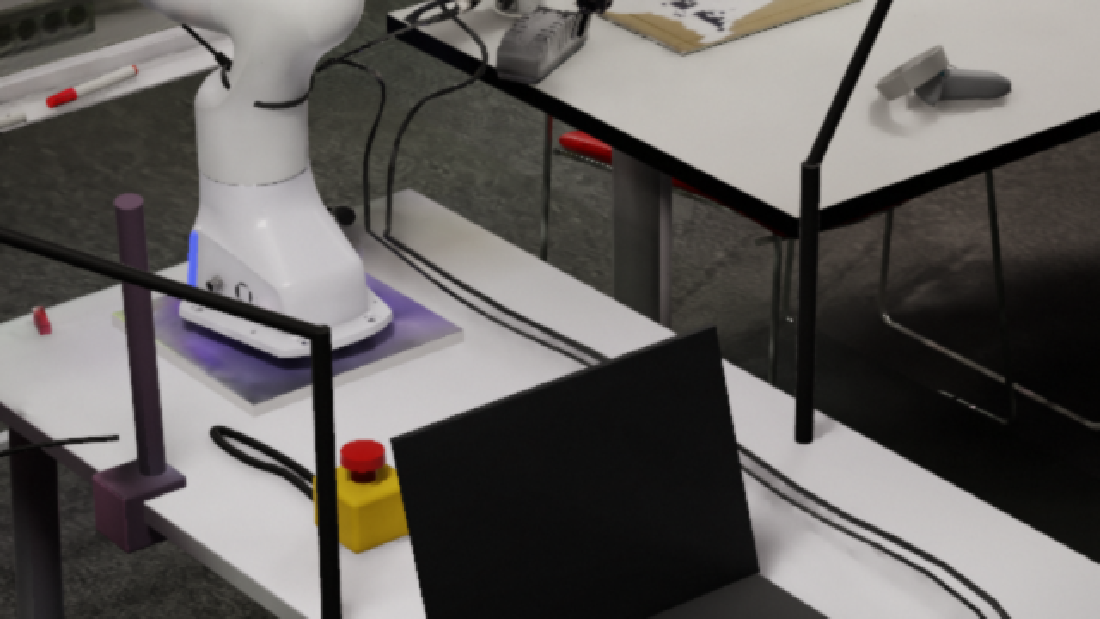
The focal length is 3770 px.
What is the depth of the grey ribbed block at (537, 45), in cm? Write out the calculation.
True span ≈ 7.3 cm
Opposite edges: (517, 20), (556, 68)
Span in the image = √((556 − 517)² + (68 − 20)²) = 62 px
Distance = focal length × true span ÷ span in the image = 3770 × 7.3 ÷ 62 = 443.9 cm
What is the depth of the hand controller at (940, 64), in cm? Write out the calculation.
True span ≈ 6.5 cm
Opposite edges: (938, 45), (944, 99)
Span in the image = √((944 − 938)² + (99 − 45)²) = 54 px
Distance = focal length × true span ÷ span in the image = 3770 × 6.5 ÷ 54 = 453.8 cm
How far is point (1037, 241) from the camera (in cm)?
568.7
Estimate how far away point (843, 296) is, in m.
5.526
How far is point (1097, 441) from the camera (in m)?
5.127
